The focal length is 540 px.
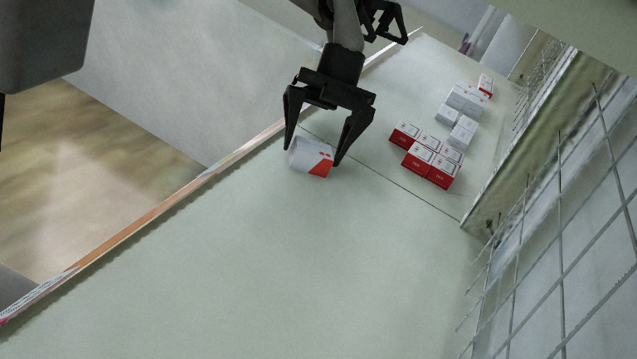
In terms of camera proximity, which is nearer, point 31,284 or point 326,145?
point 326,145

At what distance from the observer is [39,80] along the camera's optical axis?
2.609 ft

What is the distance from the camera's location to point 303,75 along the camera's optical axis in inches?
26.80

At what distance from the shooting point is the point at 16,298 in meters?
1.33

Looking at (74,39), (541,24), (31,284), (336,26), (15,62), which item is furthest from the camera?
(31,284)

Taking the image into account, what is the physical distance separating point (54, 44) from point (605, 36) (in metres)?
0.88

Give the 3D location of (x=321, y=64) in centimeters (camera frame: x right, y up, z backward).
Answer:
(0.4, 14.6, -68.8)

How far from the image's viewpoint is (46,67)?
79.5 centimetres

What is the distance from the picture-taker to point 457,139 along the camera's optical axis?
0.96m

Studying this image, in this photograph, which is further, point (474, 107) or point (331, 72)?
point (474, 107)

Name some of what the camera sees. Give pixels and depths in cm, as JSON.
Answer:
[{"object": "red white box", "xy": [409, 131], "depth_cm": 87.2}]

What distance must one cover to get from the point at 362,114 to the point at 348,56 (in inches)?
2.94

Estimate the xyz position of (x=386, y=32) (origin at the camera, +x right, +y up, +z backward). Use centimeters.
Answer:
(12.8, 27.3, -101.1)

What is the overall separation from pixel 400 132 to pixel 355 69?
0.670 feet

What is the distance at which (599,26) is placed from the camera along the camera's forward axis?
24 mm

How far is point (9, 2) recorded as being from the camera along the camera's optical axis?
0.69 m

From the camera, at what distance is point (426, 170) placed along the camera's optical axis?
807mm

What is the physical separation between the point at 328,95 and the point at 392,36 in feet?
1.27
